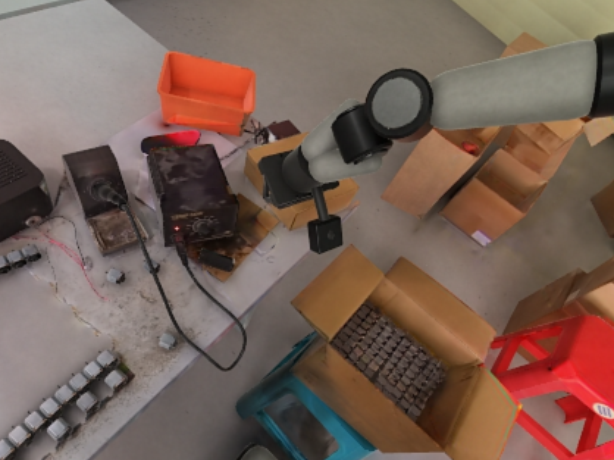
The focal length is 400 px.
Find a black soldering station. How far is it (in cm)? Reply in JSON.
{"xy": [194, 185], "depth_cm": 60.2}
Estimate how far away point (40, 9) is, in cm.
89.1
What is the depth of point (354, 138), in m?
0.425
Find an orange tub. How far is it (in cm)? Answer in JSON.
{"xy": [212, 94], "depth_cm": 85.5}
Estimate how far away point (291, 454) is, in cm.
113.4
